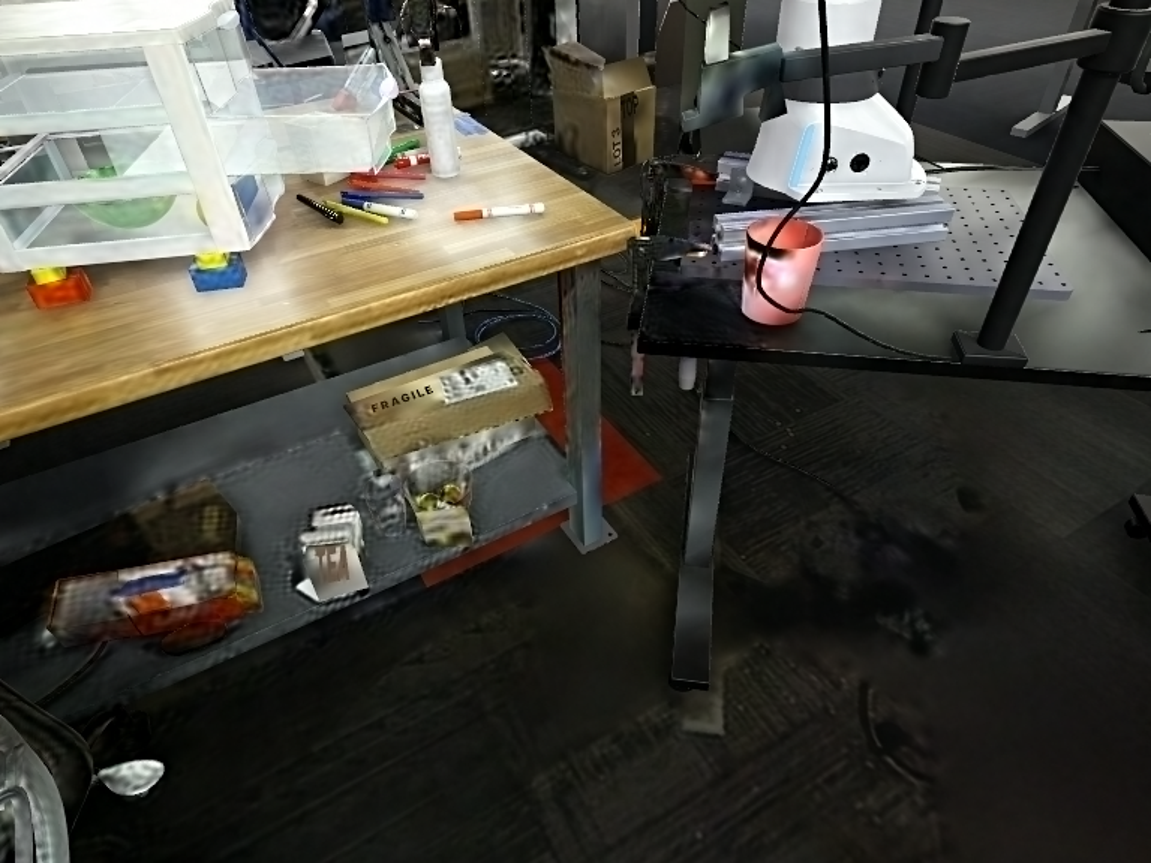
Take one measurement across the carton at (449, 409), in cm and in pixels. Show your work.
Real size ~ 40.5 cm
Edges: (364, 443), (542, 374)
Size in the image = sqrt((542 - 364)**2 + (443 - 374)**2) = 191 px
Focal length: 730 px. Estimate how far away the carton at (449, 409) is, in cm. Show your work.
Distance from the camera = focal length * real size / size in the image = 730 * 40.5 / 191 = 154.8 cm
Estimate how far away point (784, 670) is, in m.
1.359
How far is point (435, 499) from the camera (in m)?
1.452
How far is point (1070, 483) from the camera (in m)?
1.704
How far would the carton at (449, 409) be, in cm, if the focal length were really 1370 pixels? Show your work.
Distance from the camera = focal length * real size / size in the image = 1370 * 40.5 / 191 = 290.5 cm
